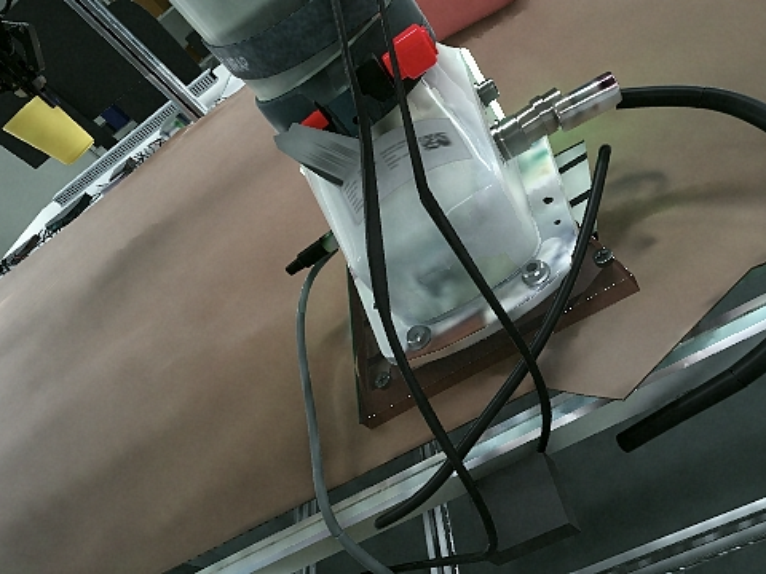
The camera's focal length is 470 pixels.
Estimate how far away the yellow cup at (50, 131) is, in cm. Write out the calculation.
Physical size ≈ 6.5 cm
Edge pixels: (40, 149), (62, 110)
Size in pixels = √((62 − 40)² + (149 − 110)²) = 45 px
Distance from the camera = focal length × physical size ÷ size in pixels = 470 × 6.5 ÷ 45 = 67.9 cm
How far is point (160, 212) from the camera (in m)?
0.902
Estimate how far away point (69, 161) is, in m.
0.717
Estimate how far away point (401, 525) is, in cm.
108.8
